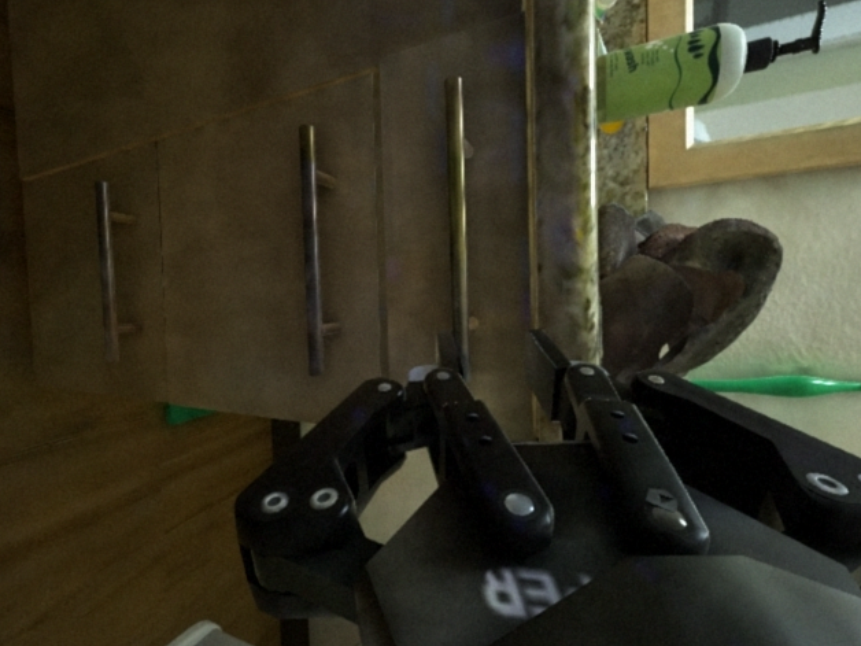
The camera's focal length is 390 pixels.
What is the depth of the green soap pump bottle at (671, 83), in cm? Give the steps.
True size ≈ 6.8 cm
Opposite edges: (660, 39), (678, 109)
Apparent size = sqrt((678 - 660)^2 + (109 - 39)^2) = 72 px
Depth = focal length * true size / apparent size = 390 * 6.8 / 72 = 36.8 cm
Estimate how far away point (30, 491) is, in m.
0.64
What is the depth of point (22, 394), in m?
0.63
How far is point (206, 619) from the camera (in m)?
0.92
